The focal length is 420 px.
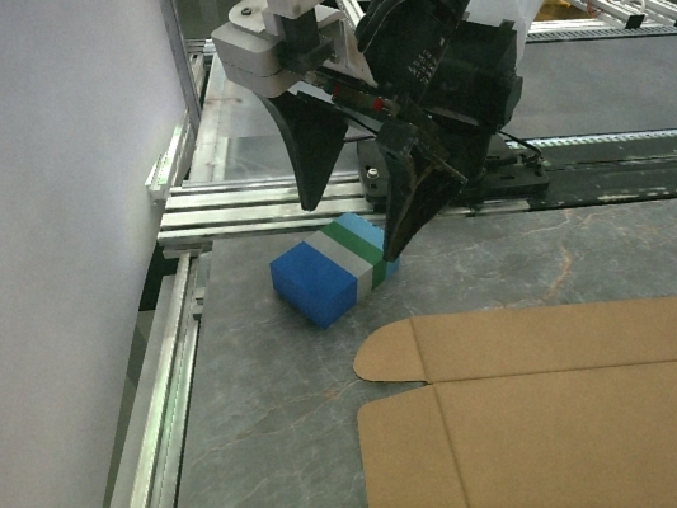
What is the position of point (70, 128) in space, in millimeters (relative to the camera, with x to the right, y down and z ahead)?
(-203, -95, 312)

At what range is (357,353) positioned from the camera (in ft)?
1.052

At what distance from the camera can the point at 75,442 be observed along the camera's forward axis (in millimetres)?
278

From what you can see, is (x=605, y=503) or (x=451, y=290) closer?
(x=605, y=503)

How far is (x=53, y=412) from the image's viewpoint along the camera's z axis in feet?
0.838

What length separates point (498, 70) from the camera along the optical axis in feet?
1.141

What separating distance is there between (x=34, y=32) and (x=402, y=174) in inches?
10.21

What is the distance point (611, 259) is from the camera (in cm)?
39.8

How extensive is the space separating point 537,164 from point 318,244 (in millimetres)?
271

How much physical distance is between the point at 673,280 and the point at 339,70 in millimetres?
352

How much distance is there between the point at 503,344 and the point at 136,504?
281 millimetres

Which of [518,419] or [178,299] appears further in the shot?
[178,299]

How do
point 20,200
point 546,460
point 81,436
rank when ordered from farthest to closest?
point 81,436
point 546,460
point 20,200

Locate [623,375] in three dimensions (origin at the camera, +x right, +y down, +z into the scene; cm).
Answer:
(20.4, 8.7, 30.8)

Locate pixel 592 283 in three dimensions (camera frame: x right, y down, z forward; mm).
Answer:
(223, 26, 376)

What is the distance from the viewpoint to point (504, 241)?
41.5cm

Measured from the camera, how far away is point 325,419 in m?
0.286

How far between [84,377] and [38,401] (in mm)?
61

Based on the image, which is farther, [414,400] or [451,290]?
[451,290]

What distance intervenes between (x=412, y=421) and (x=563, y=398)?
0.108 metres

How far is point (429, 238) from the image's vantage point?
0.418m

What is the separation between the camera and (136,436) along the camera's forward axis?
0.331m

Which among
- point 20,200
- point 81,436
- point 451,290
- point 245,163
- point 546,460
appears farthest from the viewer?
point 245,163
